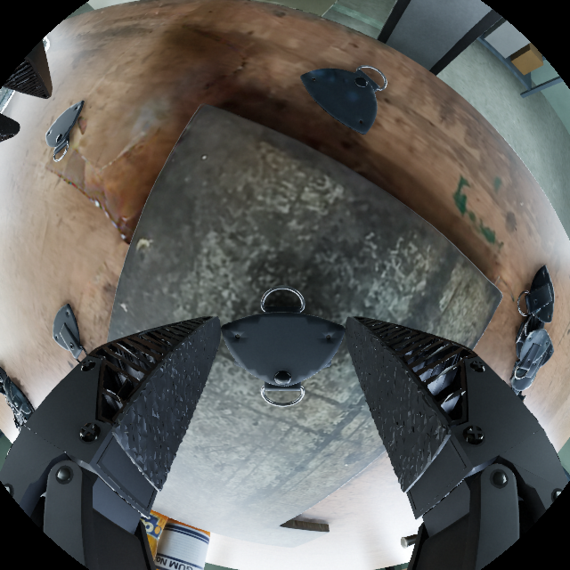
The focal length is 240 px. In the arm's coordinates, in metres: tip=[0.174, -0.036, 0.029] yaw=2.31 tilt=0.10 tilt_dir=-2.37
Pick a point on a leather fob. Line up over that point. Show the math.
Leather fob: pixel (543, 305)
Where the gripper would land: (283, 313)
Error right in the image ≈ 0.232 m
Error up in the image ≈ -0.006 m (measured in the arm's xy plane; from this camera angle, the point appears above the landing spot)
Image right, in the arm's axes = (cos(yaw), sin(yaw)) = (cos(2.31), sin(2.31)) = (-0.674, 0.739)
Image up, in the arm's axes = (-sin(yaw), cos(yaw)) = (-0.739, -0.674)
Move = error right × image right + error up × image up = 0.232 × (-0.674, 0.739) + (-0.006) × (-0.739, -0.674) = (-0.152, 0.175) m
New position = tip + move = (0.174, -0.036) + (-0.152, 0.175) = (0.022, 0.139) m
Distance to move = √((-0.152)² + 0.175²) = 0.232 m
Already lined up (within 0.02 m)? 0.232 ≥ 0.02, so no
